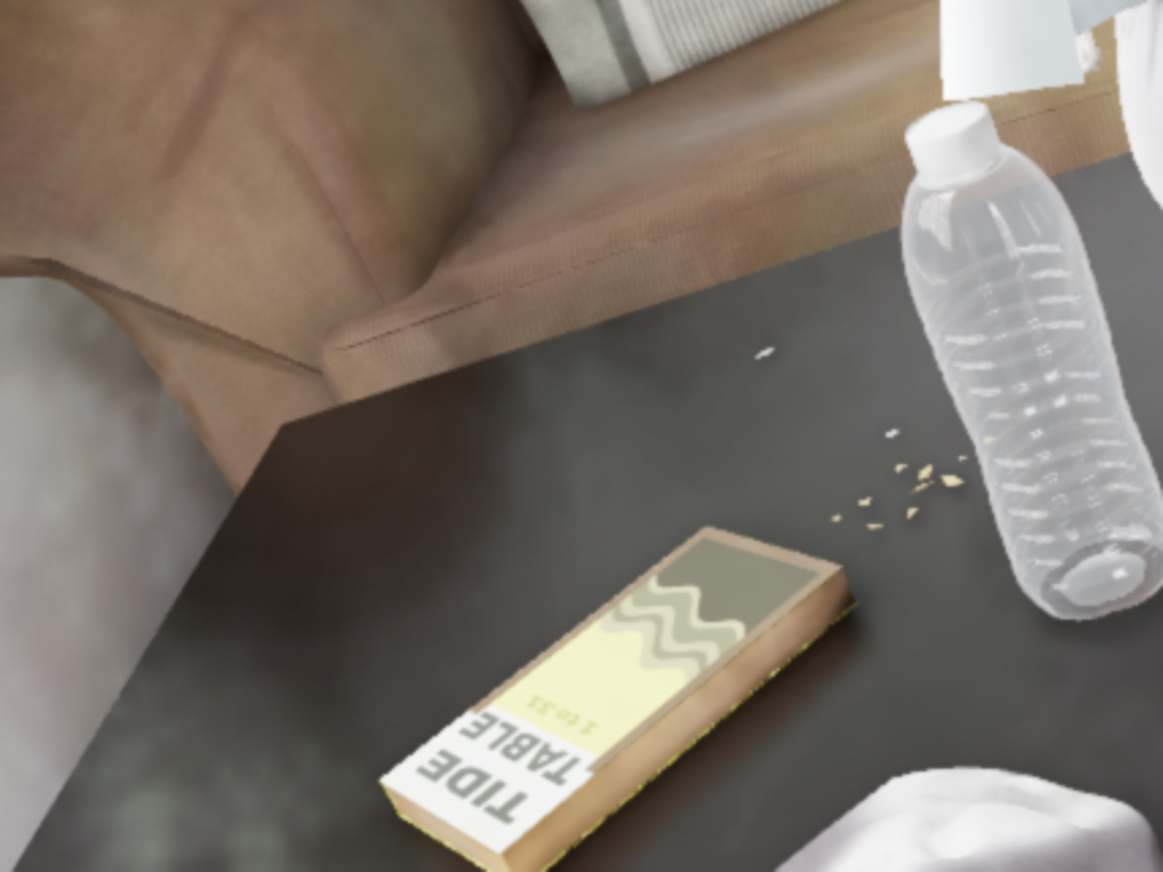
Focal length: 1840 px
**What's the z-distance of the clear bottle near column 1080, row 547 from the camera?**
Around 0.657 meters.

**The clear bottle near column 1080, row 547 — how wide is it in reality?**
Something like 0.058 meters.

